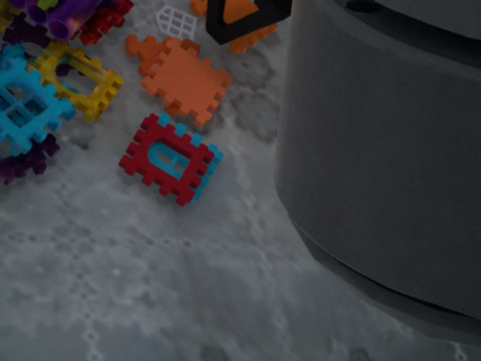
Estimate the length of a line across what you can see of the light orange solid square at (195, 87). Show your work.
Real size: about 4.6 cm
Opposite edges: (156, 61), (219, 103)
Apparent size = sqrt((219 - 156)^2 + (103 - 61)^2) = 76 px
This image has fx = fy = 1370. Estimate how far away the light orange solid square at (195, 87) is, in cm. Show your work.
Depth = focal length * real size / apparent size = 1370 * 4.6 / 76 = 82.9 cm
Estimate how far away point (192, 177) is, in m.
0.784
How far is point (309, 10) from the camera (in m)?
0.304
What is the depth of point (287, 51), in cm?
32.5
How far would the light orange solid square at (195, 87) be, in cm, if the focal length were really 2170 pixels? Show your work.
Depth = focal length * real size / apparent size = 2170 * 4.6 / 76 = 131.3 cm
